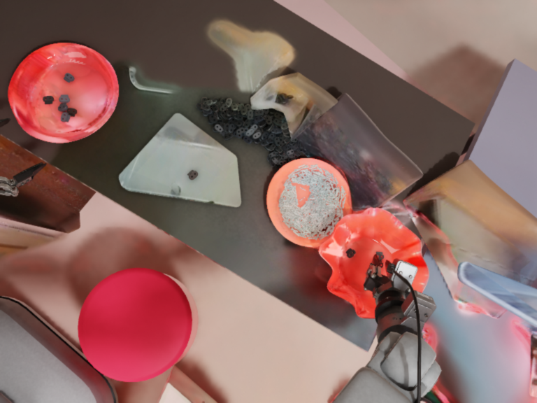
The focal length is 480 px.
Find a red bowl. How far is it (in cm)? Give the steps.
Pixel: (89, 79)
Endpoints: (14, 116), (112, 67)
Apparent size = sqrt((112 - 14)**2 + (116 - 67)**2) = 110 px
Physical size ~ 22.0 cm
Distance = focal length * physical size / apparent size = 480 * 22.0 / 110 = 96.0 cm
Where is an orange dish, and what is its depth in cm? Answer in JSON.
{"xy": [281, 176], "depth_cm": 106.1}
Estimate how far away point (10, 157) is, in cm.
144.8
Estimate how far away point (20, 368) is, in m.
1.222
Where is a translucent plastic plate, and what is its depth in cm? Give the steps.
Pixel: (213, 182)
Endpoints: (178, 198), (190, 121)
Apparent size = sqrt((190 - 178)**2 + (198 - 121)**2) = 78 px
Physical size ~ 17.7 cm
Distance = focal length * physical size / apparent size = 480 * 17.7 / 78 = 108.9 cm
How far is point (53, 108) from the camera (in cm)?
102.2
